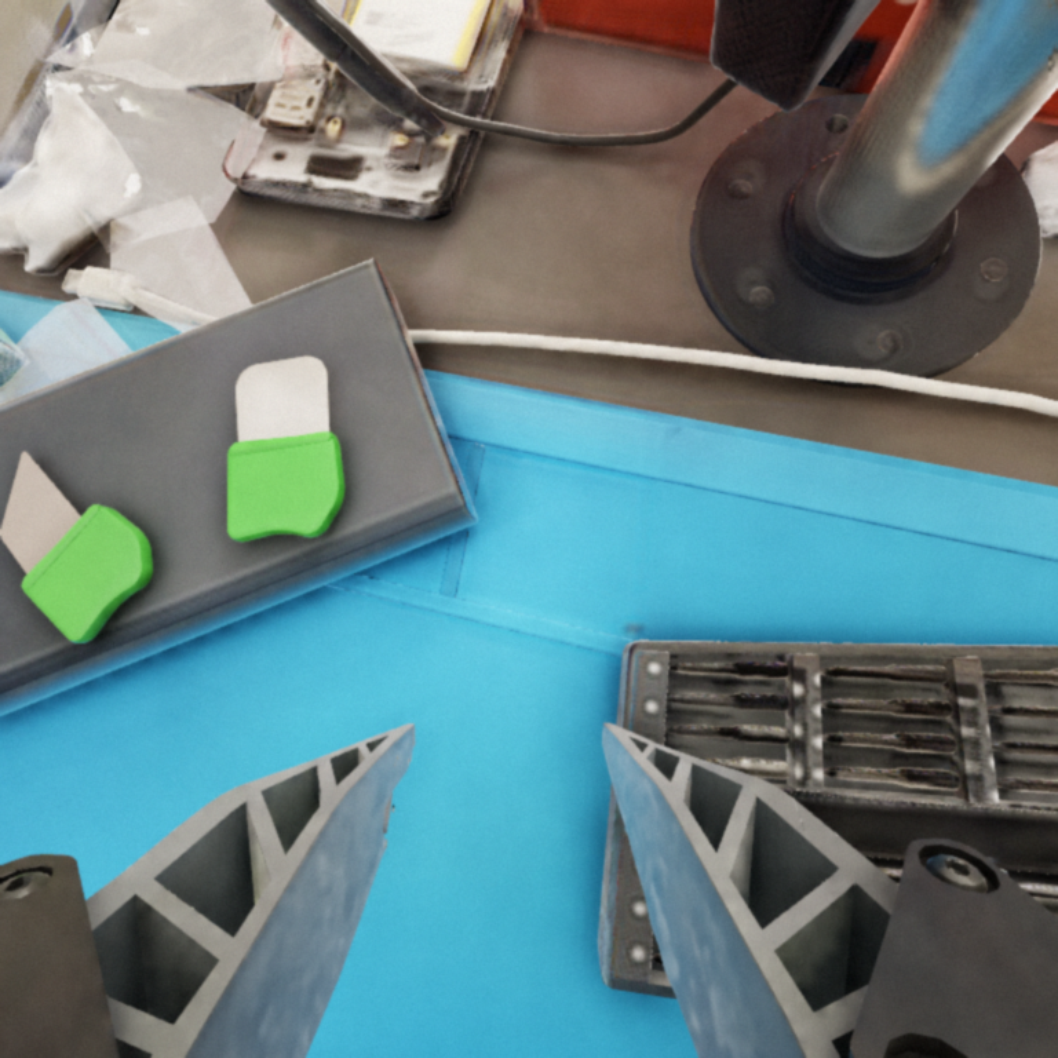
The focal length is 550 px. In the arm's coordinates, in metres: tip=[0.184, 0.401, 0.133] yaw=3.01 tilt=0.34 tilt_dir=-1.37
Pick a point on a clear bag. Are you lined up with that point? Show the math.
Clear bag: pixel (153, 212)
Spot straight below the gripper: (527, 709)
Offset right in the picture: about -0.125 m
Offset up in the picture: about 0.157 m
Picture right, in the arm's axes = (cos(yaw), sin(yaw)) = (cos(3.01), sin(3.01)) = (-0.991, 0.131)
Picture up, in the arm's axes = (-sin(yaw), cos(yaw)) = (-0.131, -0.991)
Move = offset right * picture right + offset up * picture up = -0.125 * (-0.991, 0.131) + 0.157 * (-0.131, -0.991) = (0.103, -0.172) m
Target = tip + move = (0.184, 0.401) + (0.103, -0.172) = (0.287, 0.229) m
Length of the move = sqrt(0.103^2 + (-0.172)^2) = 0.200 m
Lined up (within 0.02 m)? 0.200 >= 0.02, so no
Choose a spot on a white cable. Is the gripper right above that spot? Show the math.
White cable: pixel (422, 335)
Spot straight below the gripper: (527, 709)
Offset right in the picture: about -0.033 m
Offset up in the picture: about 0.110 m
Picture right, in the arm's axes = (cos(yaw), sin(yaw)) = (cos(3.01), sin(3.01)) = (-0.991, 0.131)
Picture up, in the arm's axes = (-sin(yaw), cos(yaw)) = (-0.131, -0.991)
Move = offset right * picture right + offset up * picture up = -0.033 * (-0.991, 0.131) + 0.110 * (-0.131, -0.991) = (0.018, -0.113) m
Target = tip + move = (0.184, 0.401) + (0.018, -0.113) = (0.202, 0.288) m
Length of the move = sqrt(0.018^2 + (-0.113)^2) = 0.114 m
Lined up (within 0.02 m)? 0.114 >= 0.02, so no
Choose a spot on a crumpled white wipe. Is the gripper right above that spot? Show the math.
Crumpled white wipe: pixel (29, 221)
Spot straight below the gripper: (527, 709)
Offset right in the picture: about -0.161 m
Offset up in the picture: about 0.150 m
Picture right, in the arm's axes = (cos(yaw), sin(yaw)) = (cos(3.01), sin(3.01)) = (-0.991, 0.131)
Picture up, in the arm's axes = (-sin(yaw), cos(yaw)) = (-0.131, -0.991)
Move = offset right * picture right + offset up * picture up = -0.161 * (-0.991, 0.131) + 0.150 * (-0.131, -0.991) = (0.140, -0.170) m
Target = tip + move = (0.184, 0.401) + (0.140, -0.170) = (0.324, 0.231) m
Length of the move = sqrt(0.140^2 + (-0.170)^2) = 0.220 m
Lined up (within 0.02 m)? 0.220 >= 0.02, so no
